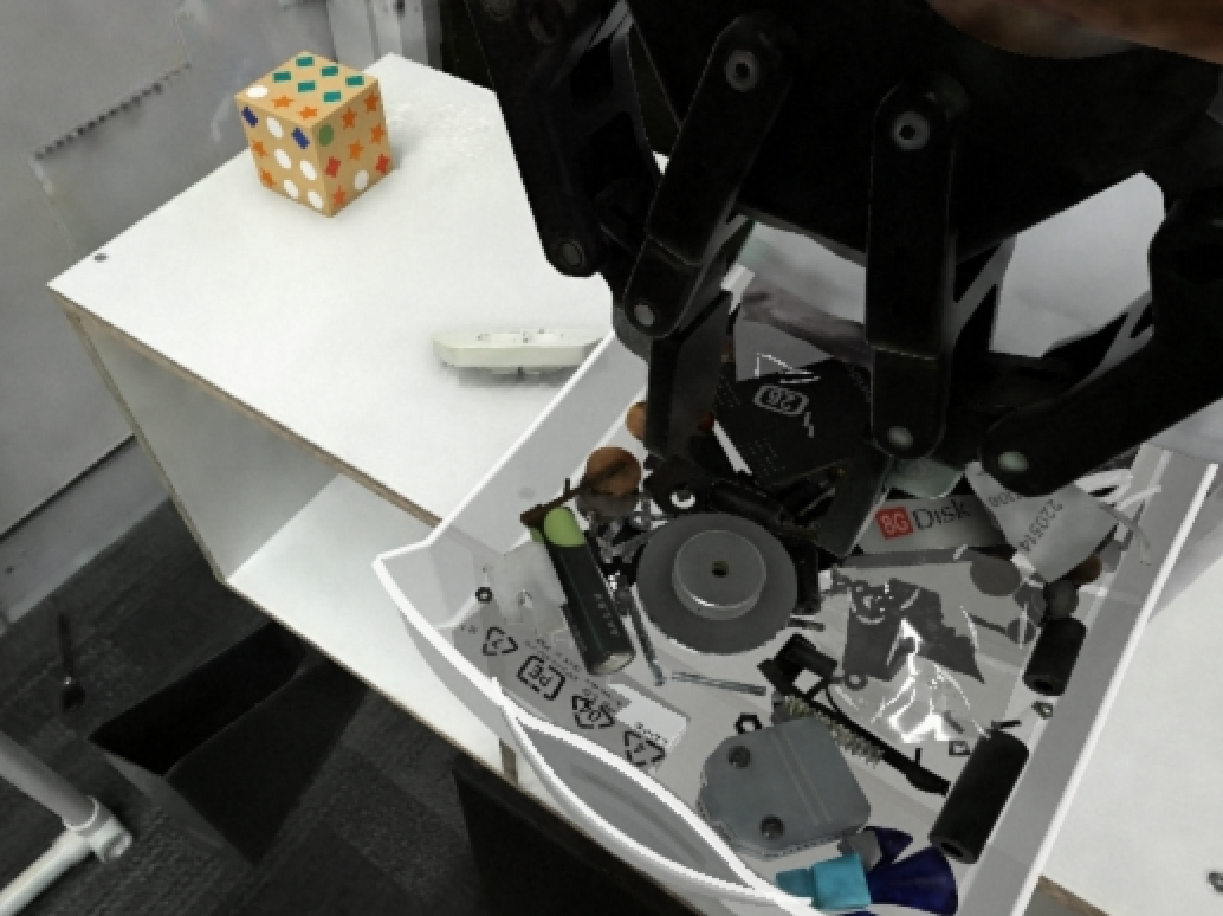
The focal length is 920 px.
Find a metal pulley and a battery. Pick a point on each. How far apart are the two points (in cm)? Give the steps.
Metal pulley: pixel (722, 607), depth ≈ 24.2 cm
Battery: pixel (597, 609), depth ≈ 24.4 cm
Gap across the image ≈ 3.3 cm
Depth gap = 24.4 - 24.2 = 0.2 cm
Total distance = √(gap across the image² + depth gap²) = √(3.3² + 0.2²) = 3.3 cm
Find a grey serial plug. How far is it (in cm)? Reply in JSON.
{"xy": [791, 801], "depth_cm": 21.6}
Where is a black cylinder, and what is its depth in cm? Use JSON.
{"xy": [947, 834], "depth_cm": 21.3}
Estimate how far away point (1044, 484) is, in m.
0.149
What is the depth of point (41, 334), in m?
1.270
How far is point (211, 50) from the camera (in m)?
1.258
